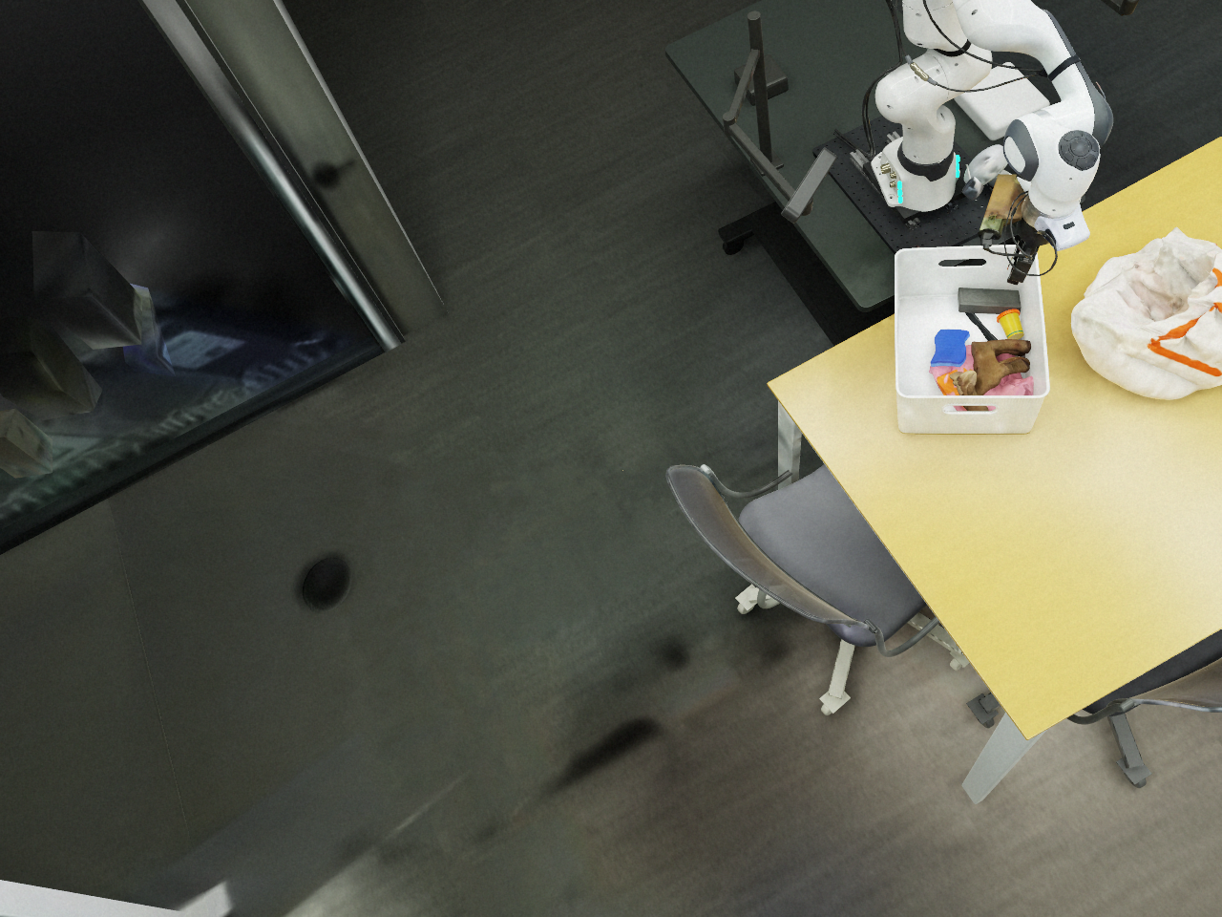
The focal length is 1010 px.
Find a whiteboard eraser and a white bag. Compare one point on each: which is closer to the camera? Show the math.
Whiteboard eraser: pixel (979, 296), depth ≈ 224.5 cm
White bag: pixel (1124, 329), depth ≈ 201.0 cm
Comparison: 201.0 < 224.5
Closer: white bag
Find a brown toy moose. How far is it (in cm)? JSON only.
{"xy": [972, 384], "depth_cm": 207.6}
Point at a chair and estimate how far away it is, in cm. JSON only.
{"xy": [842, 564], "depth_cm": 227.7}
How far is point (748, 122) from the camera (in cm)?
271.6
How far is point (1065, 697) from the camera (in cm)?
184.1
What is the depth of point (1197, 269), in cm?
202.5
